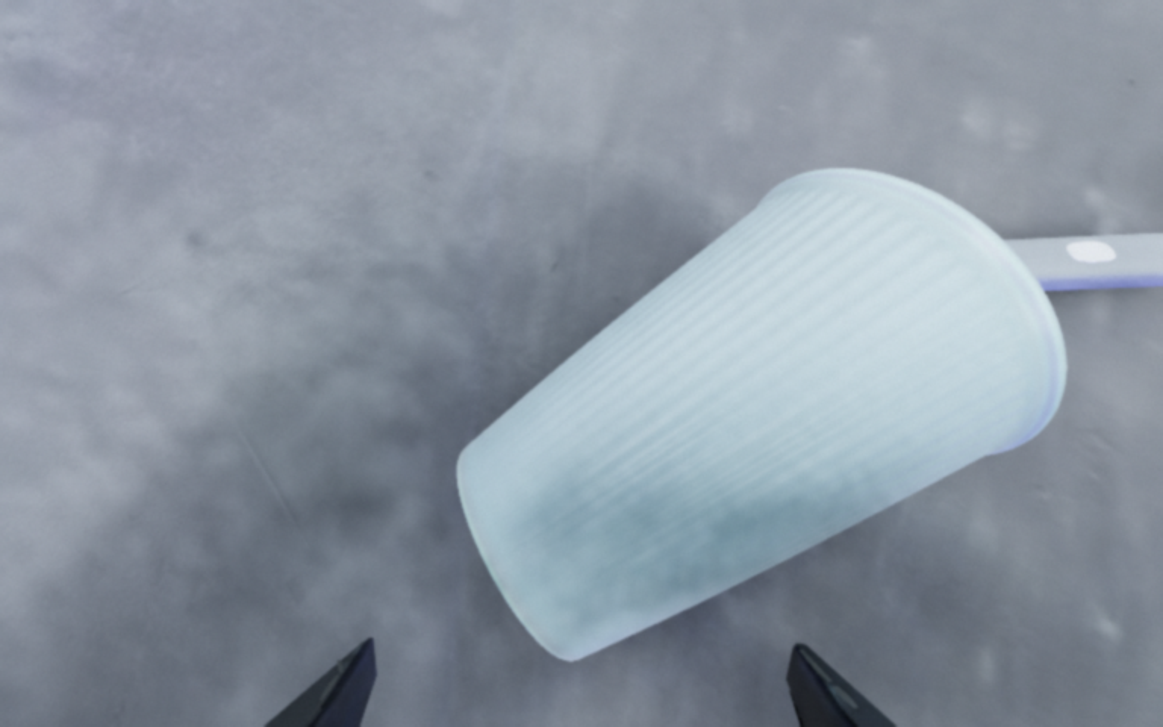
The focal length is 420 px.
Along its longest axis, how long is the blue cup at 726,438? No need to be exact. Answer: 11cm
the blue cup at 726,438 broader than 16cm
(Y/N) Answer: N
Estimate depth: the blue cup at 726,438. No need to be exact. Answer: 7cm
